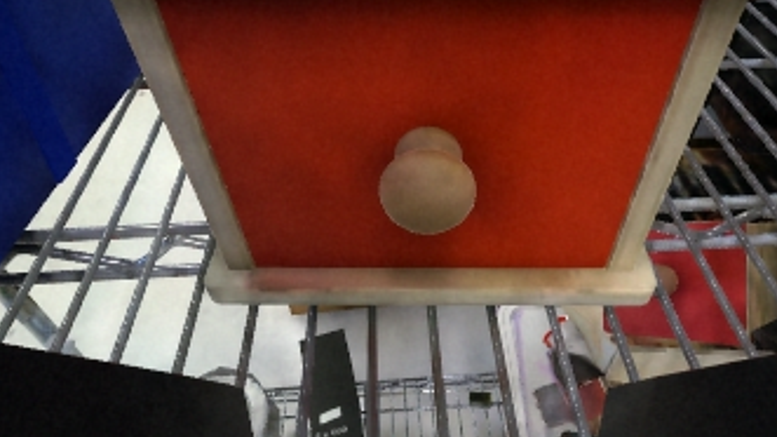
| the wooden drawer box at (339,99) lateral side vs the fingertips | Left |
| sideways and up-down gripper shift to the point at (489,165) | Right: 1.6 cm and up: 1.8 cm |
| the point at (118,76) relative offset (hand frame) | Left: 15.0 cm, up: 2.8 cm and forward: 20.6 cm |
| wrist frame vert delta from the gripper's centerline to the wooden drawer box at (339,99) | Up: 3.7 cm |
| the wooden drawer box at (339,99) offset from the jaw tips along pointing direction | 7.1 cm |
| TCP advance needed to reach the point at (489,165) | 7.9 cm |
